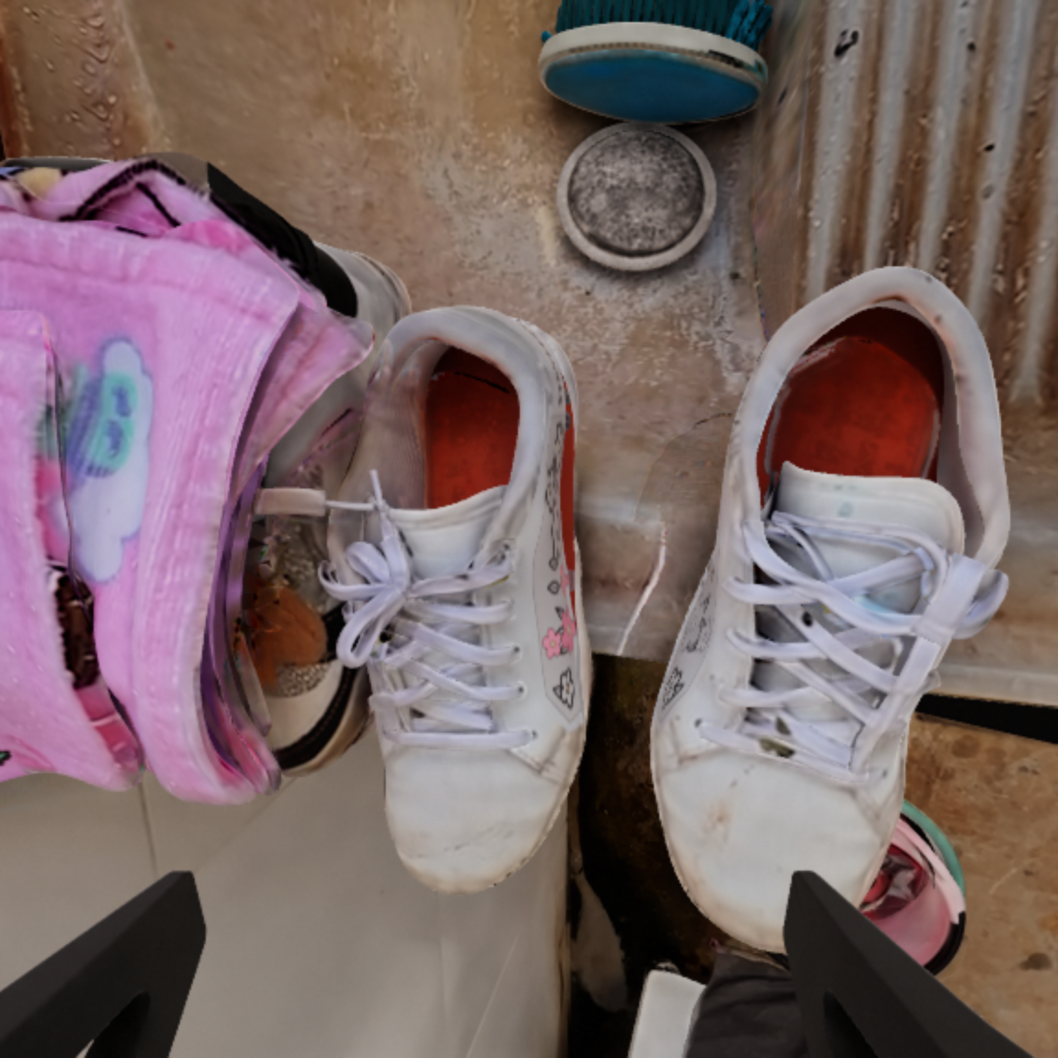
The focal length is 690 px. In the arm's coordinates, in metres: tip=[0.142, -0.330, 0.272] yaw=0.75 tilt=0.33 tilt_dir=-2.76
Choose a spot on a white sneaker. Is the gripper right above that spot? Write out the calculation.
White sneaker: at (809, 671)
Where the gripper would land: (661, 564)
Gap right in the image ≈ 0.051 m
Gap up in the image ≈ -0.007 m
Image right, in the arm's axes = (cos(yaw), sin(yaw)) = (cos(0.75), sin(0.75)) = (0.732, 0.682)
Image up, in the arm's axes = (-sin(yaw), cos(yaw)) = (-0.682, 0.732)
Move = gap right × image right + gap up × image up = 0.051 × (0.732, 0.682) + (-0.007) × (-0.682, 0.732) = (0.042, 0.030) m
Goal = tip + move = (0.142, -0.330) + (0.042, 0.030) = (0.184, -0.300) m
Length of the move = √(0.042² + 0.030²) = 0.052 m
Lined up (within 0.02 m)? 0.052 ≥ 0.02, so no
